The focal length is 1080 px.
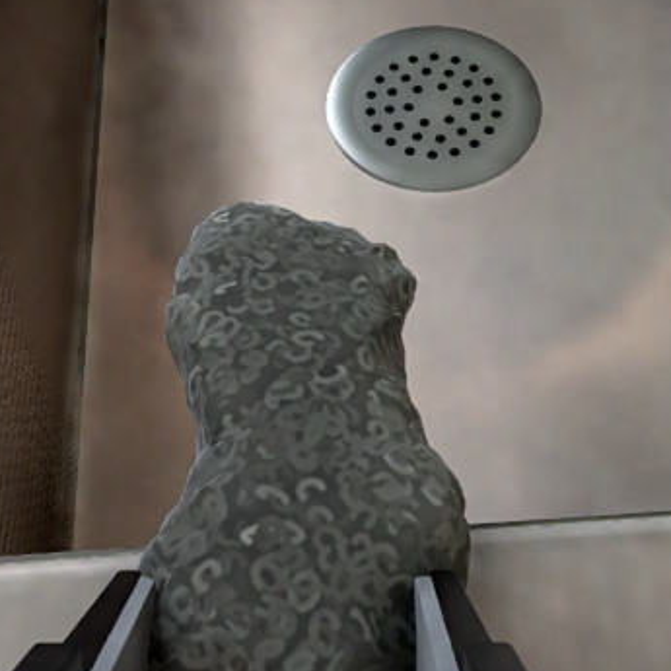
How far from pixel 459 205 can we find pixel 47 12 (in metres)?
0.219

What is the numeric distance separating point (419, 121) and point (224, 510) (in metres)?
0.394

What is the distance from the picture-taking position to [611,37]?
22.97 inches

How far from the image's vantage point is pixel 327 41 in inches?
23.23

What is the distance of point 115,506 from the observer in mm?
467

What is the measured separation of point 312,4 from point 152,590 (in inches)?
18.52

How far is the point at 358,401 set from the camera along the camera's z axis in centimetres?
21.6

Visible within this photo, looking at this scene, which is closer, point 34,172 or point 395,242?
point 34,172

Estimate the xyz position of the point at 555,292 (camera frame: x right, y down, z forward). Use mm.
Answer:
(103, -20, 509)

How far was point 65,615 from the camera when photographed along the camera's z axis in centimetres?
24.1

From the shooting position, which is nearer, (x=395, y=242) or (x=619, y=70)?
(x=395, y=242)

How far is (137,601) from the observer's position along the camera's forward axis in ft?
0.613

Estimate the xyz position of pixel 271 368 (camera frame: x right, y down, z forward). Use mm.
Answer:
(-13, 7, 218)

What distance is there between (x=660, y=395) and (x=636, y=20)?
228 mm

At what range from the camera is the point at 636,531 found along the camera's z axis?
246mm

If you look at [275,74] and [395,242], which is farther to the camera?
[275,74]

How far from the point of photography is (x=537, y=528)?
9.74 inches
